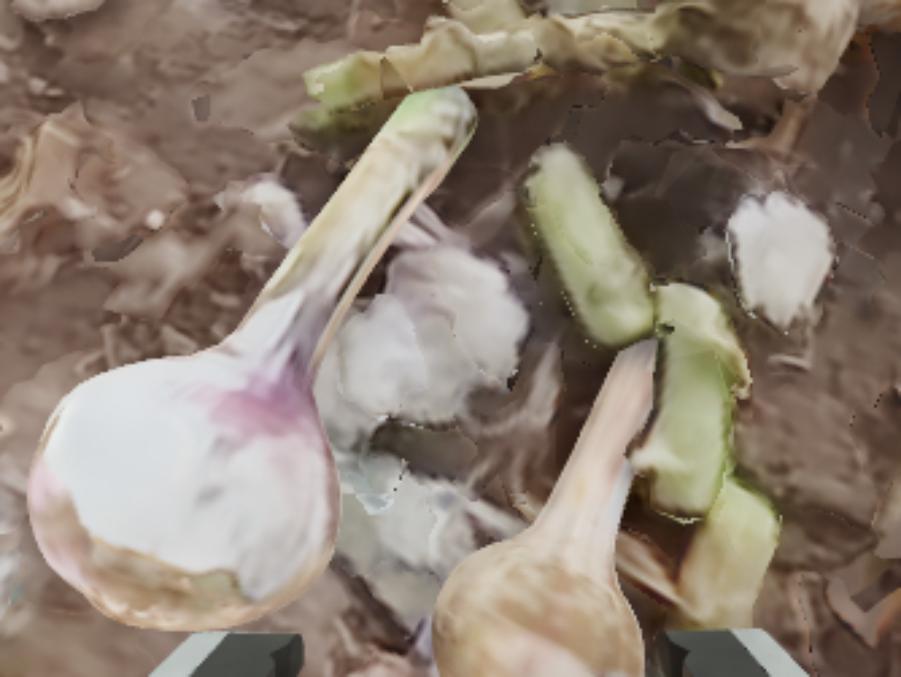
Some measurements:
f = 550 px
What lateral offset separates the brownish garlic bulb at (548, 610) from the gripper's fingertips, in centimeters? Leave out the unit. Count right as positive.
1
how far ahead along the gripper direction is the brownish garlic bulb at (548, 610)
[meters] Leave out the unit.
0.01
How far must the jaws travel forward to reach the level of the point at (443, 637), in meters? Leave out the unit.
0.02
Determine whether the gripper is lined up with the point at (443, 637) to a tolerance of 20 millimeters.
yes
